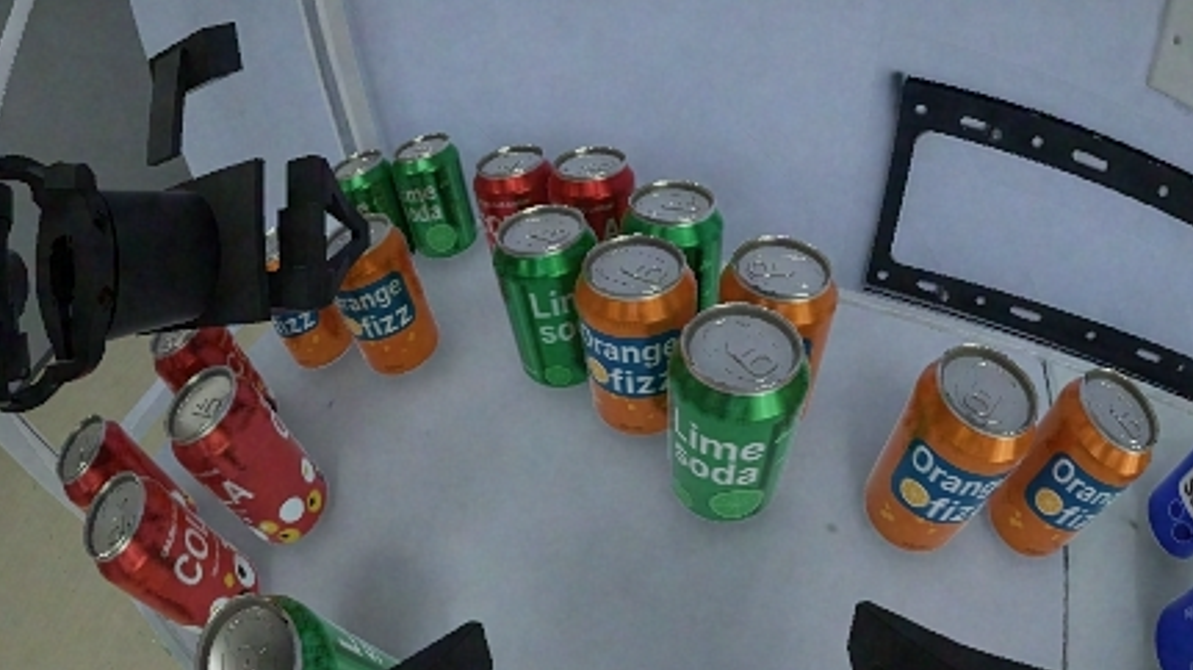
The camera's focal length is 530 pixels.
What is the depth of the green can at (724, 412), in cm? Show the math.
Physical size ≈ 6.1 cm
Endpoints: (667, 412), (802, 412)
Size in pixels = 802 - 667 = 135 px
Distance from the camera = focal length · physical size / size in pixels = 530 · 6.1 / 135 = 23.9 cm
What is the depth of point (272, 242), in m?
0.33
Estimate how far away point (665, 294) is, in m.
0.26
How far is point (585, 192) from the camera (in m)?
0.35
